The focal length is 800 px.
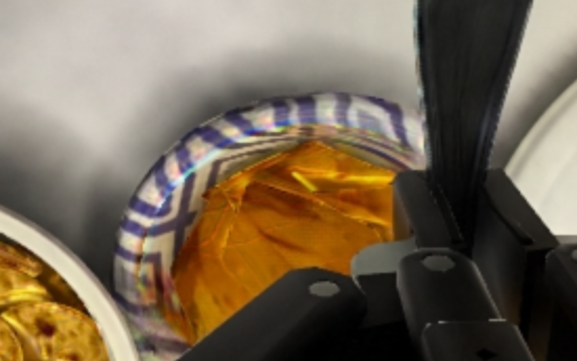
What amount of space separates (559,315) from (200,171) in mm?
170

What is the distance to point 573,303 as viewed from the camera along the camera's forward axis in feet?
0.375

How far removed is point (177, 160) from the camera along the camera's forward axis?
0.891 ft

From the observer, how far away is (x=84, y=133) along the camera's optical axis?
0.307 metres

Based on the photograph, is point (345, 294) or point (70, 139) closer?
point (345, 294)

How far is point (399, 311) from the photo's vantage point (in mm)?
120

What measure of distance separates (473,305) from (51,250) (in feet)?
0.580

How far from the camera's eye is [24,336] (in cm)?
29.6

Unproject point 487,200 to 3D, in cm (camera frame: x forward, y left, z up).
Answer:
(15.1, -3.7, -0.4)

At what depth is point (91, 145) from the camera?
0.309m

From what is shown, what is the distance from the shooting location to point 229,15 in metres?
0.295

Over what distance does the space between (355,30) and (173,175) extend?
0.286 ft

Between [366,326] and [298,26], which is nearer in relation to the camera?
[366,326]

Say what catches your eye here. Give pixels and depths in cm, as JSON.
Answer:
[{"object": "corn chip", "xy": [303, 164], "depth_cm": 29.3}, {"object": "metal utensil", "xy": [458, 9], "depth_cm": 13.7}]

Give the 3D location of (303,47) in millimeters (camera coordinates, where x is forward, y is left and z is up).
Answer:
(298, -5, 50)

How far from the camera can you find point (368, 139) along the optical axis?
0.284 m

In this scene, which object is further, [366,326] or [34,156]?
[34,156]

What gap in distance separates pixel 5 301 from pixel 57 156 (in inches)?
2.34
